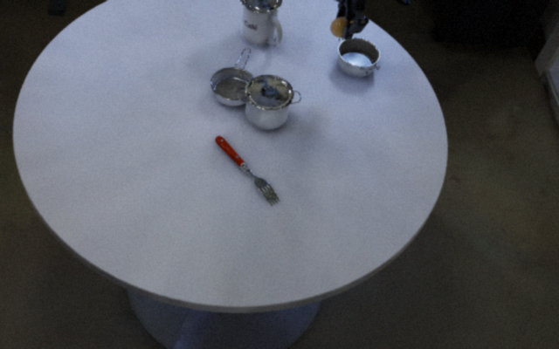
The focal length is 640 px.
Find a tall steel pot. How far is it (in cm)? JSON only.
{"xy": [267, 123], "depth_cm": 131.7}
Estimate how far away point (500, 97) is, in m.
2.54
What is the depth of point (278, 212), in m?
1.22
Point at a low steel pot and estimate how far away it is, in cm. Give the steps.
Pixel: (355, 51)
Opposite edges: (338, 57), (379, 57)
Apparent span = 379 − 338 = 41 px
Actual span ≈ 9.6 cm
Depth = focal length × actual span ÷ apparent span = 640 × 9.6 ÷ 41 = 149.9 cm
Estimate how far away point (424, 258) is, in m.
2.05
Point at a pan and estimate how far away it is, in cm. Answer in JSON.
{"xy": [226, 85], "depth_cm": 139.9}
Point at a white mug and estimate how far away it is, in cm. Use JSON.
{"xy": [258, 34], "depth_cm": 145.8}
